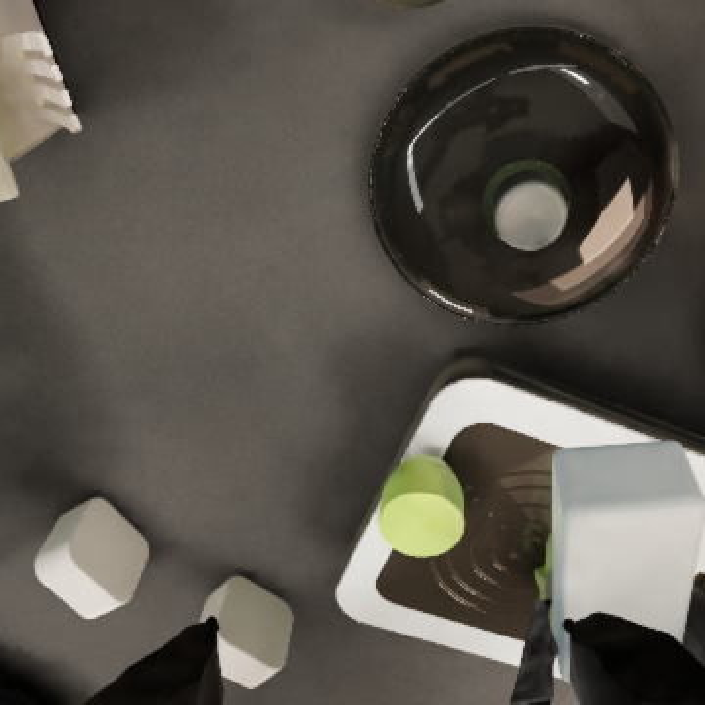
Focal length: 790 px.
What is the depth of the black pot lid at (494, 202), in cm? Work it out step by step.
Actual size ≈ 11.2 cm
Edges: (411, 286), (633, 64)
Size in the image = √((633 − 411)² + (286 − 64)²) = 314 px
Distance = focal length × actual size ÷ size in the image = 790 × 11.2 ÷ 314 = 28.2 cm
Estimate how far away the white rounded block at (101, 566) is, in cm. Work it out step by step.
Actual size ≈ 4.9 cm
Edges: (55, 524), (132, 594)
Size in the image = √((132 − 55)² + (594 − 524)²) = 104 px
Distance = focal length × actual size ÷ size in the image = 790 × 4.9 ÷ 104 = 37.2 cm
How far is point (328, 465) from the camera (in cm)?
37.5
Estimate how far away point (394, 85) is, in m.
0.28
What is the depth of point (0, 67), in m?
0.21
